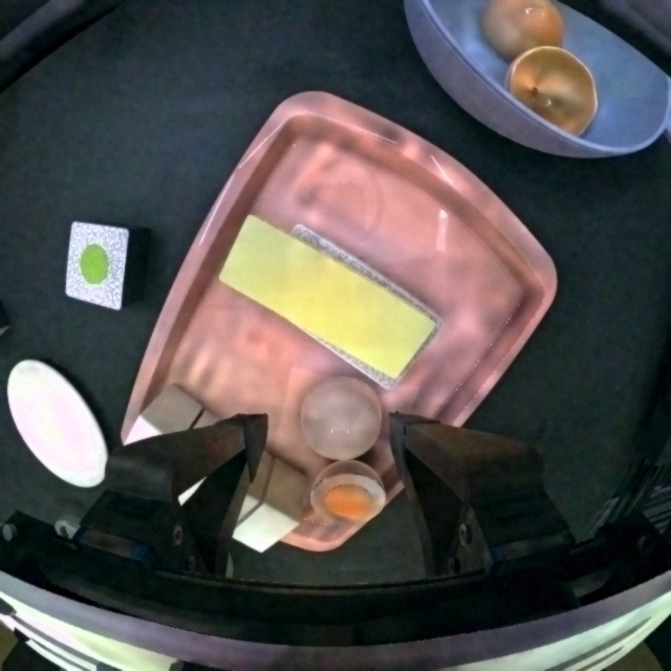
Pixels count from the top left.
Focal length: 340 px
Question: How far does the hand have to reach forward to get level with the white round plate seen at <48, 394> (mm)?
Answer: 24 mm.

Question: Camera frame question: should the TCP go up or down to point at pixel <550, 492>?
Answer: Go down to aim at pixel <550, 492>.

Question: Along the line the hand is pointing, how far ahead of the fingertips does pixel <277, 114> lie (mm)?
Answer: Roughly 11 mm ahead of the tips.

Question: What distance is pixel <550, 492> from the camera at (mm)?
Answer: 188 mm, roughly.

Question: Work out where to send the fingers, relative to themselves, to reach pixel <331, 103>. Give it in mm.
Answer: 2 mm to the right, 131 mm up and 11 mm forward, gripper frame.

Question: In its own camera frame, must the tool tip rise or drop to point straight at pixel <277, 114>?
Answer: Up, as the camera sees it.

